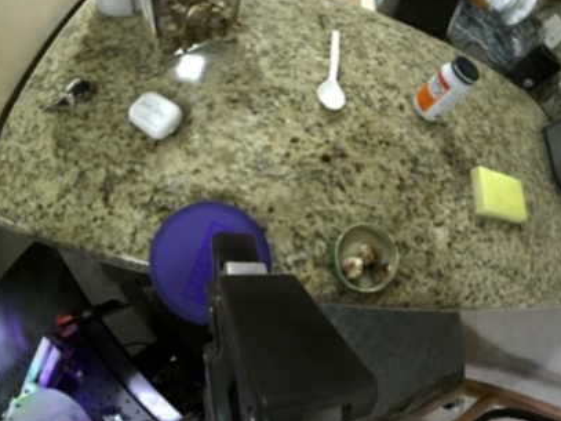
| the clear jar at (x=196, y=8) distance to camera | 26.7 centimetres |
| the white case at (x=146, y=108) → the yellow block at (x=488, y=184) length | 45.3 centimetres |
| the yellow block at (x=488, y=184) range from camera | 34.4 centimetres |
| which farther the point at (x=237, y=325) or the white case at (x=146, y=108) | the white case at (x=146, y=108) |
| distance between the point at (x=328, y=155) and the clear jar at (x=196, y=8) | 23.1 centimetres |
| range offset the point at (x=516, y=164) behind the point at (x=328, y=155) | 7.2 centimetres |
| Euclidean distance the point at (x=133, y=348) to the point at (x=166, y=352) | 39.3 centimetres |
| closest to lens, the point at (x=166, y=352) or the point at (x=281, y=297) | the point at (x=281, y=297) |
